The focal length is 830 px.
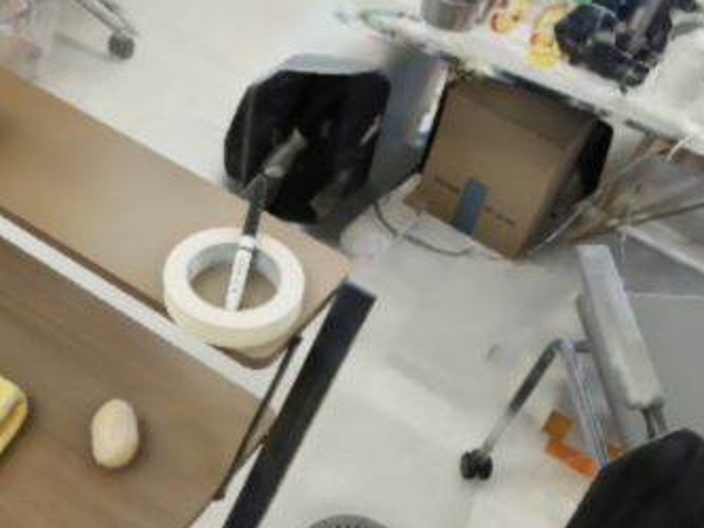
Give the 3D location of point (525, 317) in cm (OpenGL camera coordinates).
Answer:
(39.1, -12.6, -190.0)

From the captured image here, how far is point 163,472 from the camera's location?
2.305ft

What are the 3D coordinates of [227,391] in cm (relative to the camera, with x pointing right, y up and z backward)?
(-11.8, -12.2, -77.3)

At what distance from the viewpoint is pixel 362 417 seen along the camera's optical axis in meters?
1.633

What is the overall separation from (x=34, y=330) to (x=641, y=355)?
0.691 m

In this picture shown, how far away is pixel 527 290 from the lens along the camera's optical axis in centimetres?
196.3

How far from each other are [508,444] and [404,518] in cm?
28.6

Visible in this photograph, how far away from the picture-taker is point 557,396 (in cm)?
175.7

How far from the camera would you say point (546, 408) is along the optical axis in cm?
172.9

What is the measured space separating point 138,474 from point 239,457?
3.57 inches

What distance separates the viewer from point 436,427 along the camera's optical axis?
5.402 feet

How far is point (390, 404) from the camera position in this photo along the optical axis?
1666 mm

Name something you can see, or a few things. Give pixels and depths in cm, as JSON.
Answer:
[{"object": "white tape roll", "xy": [252, 334], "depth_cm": 64.1}]

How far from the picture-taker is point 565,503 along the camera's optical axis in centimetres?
157.6

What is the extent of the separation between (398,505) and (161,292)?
3.169 ft
